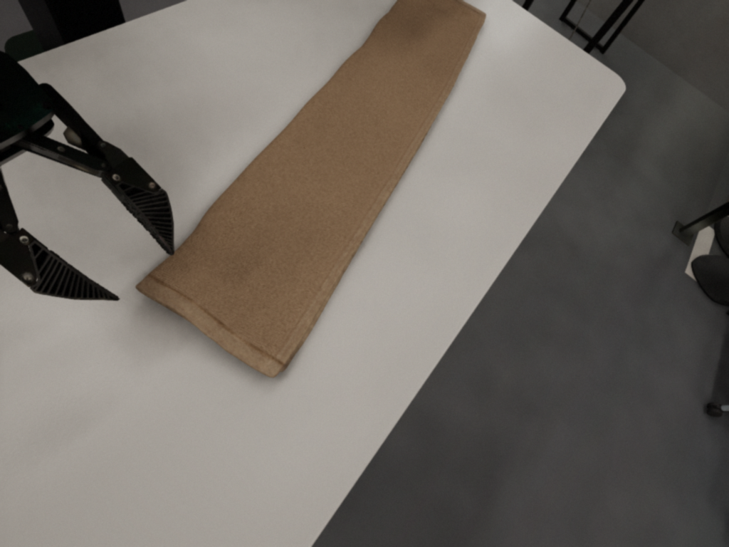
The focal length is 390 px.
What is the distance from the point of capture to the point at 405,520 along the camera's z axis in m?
1.064

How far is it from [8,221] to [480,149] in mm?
555

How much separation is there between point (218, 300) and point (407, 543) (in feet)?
3.254

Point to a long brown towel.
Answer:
(270, 284)

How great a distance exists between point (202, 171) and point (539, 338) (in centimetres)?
132.7

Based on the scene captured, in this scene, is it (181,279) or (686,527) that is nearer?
(181,279)

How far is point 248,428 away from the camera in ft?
1.158

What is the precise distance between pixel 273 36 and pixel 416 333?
497 mm

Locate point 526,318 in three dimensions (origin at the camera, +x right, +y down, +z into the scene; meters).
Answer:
(0.604, 0.169, 1.452)

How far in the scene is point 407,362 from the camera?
16.40 inches

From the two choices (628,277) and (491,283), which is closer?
(491,283)

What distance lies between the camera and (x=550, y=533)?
1.146 m

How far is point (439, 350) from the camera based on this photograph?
432 millimetres

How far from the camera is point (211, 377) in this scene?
36.4 centimetres

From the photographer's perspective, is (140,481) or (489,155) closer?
(140,481)

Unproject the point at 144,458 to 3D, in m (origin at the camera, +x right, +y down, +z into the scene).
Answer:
(-0.184, 0.154, 0.325)

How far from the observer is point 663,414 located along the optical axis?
56.05 inches

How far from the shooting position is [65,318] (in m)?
0.357
